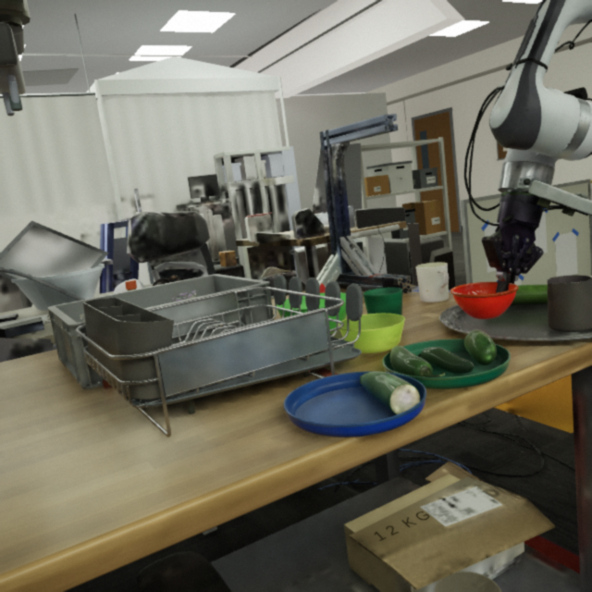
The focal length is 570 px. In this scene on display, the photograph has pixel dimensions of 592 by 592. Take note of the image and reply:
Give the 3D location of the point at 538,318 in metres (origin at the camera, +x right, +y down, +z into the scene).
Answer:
(0.452, 0.042, 1.053)

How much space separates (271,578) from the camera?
135.3cm

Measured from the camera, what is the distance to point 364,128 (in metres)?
1.444

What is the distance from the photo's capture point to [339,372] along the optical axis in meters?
0.904

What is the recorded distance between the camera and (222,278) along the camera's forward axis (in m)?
1.332

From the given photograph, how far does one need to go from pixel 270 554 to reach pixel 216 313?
0.728m

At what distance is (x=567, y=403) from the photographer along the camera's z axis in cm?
245.7

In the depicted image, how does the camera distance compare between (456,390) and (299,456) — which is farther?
(456,390)

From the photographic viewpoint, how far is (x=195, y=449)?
68.9 cm

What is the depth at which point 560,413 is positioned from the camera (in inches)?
93.24

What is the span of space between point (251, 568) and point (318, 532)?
0.209 m

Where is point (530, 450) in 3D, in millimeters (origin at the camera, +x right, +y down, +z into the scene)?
(873, 574, 2104)

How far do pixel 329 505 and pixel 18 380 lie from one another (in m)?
1.172

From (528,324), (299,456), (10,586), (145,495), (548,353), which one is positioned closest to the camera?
(10,586)

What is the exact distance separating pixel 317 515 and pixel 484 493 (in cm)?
47.2

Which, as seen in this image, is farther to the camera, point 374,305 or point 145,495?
point 374,305

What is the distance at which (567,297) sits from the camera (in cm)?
93.2

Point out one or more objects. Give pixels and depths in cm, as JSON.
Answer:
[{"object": "cut green zucchini", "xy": [405, 394], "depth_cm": 69.2}, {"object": "carton", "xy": [441, 536], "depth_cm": 123.3}, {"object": "grey dish rack", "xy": [237, 348], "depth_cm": 76.4}, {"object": "red bowl", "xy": [483, 306], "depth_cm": 95.2}]
